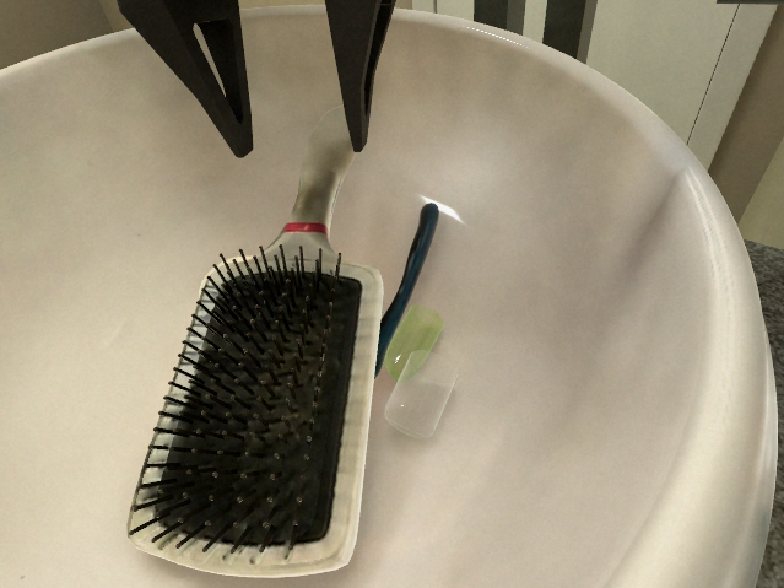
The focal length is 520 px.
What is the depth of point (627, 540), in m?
0.11
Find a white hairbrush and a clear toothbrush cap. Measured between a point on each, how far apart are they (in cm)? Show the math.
White hairbrush: at (291, 317), depth ≈ 21.7 cm
Clear toothbrush cap: at (420, 395), depth ≈ 20.9 cm
Difference across the image ≈ 6.1 cm
Depth difference = 21.7 - 20.9 = 0.8 cm
Total distance = sqrt(difference across the image^2 + depth difference^2) = sqrt(6.1^2 + 0.8^2) = 6.2 cm
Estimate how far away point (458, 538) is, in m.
0.18
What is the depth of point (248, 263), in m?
0.25
